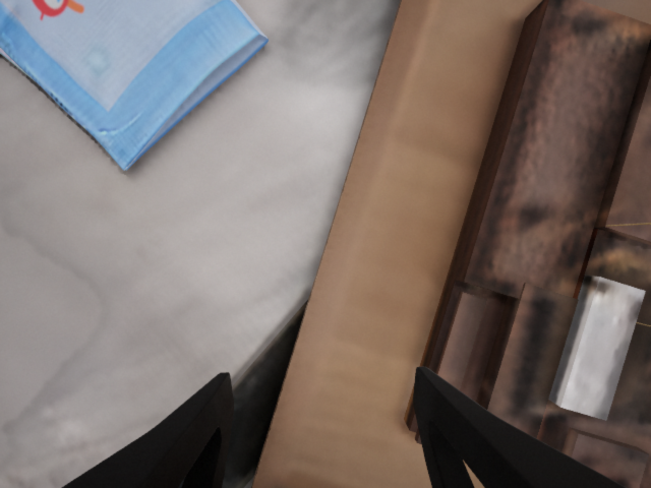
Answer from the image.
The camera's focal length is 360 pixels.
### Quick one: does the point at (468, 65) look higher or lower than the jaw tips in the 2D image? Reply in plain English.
The point at (468, 65) is higher in the 2D image.

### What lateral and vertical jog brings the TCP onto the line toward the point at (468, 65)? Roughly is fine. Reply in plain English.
To point right at the point at (468, 65), I need to shift 10 cm to the right and 10 cm up.

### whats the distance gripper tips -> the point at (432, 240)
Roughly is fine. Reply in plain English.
The point at (432, 240) is located 16 cm from the end effector's fingertips.

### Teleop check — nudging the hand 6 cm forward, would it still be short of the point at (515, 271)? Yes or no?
Yes.

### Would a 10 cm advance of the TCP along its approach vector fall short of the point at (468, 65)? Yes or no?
Yes.

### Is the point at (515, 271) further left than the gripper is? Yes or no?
No.

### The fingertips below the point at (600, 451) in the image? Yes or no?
No.

